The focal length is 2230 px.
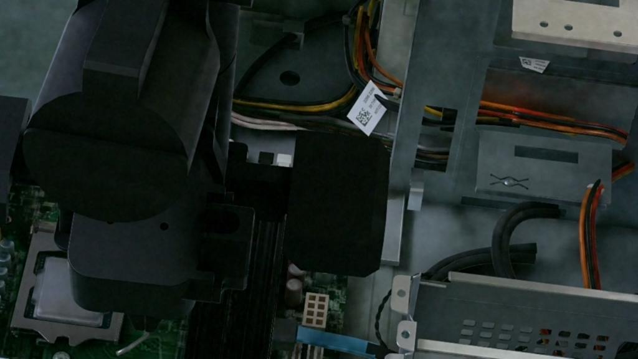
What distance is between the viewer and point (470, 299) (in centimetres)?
84.3

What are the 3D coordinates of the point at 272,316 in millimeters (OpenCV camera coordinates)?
(-20, 59, 969)

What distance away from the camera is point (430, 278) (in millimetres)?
1004

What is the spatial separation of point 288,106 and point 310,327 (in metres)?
0.133

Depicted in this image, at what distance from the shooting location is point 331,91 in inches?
42.39

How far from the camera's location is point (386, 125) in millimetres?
1066

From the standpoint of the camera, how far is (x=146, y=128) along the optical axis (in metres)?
0.743

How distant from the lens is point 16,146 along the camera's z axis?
0.879 m

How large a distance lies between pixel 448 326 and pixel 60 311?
19.1 cm

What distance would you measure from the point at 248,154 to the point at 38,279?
0.128m

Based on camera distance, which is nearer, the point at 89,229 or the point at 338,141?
the point at 89,229

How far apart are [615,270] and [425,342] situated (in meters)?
0.241

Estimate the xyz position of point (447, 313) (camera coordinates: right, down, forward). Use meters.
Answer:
(0.049, 0.051, 0.853)

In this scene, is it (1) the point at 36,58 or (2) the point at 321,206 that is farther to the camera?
(1) the point at 36,58

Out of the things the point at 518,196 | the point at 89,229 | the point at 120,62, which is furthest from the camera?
the point at 518,196

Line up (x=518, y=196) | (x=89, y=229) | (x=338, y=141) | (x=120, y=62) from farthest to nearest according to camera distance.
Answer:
(x=518, y=196), (x=338, y=141), (x=89, y=229), (x=120, y=62)

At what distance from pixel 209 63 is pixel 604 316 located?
0.606 ft

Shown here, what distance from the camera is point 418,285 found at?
82.7 cm

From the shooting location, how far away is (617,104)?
3.404 feet

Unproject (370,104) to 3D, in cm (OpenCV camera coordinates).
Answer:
(2.4, -3.4, 102.4)

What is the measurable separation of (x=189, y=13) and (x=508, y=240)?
0.883 feet

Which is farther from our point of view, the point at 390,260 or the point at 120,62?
the point at 390,260

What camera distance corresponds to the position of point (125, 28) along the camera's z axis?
747 mm
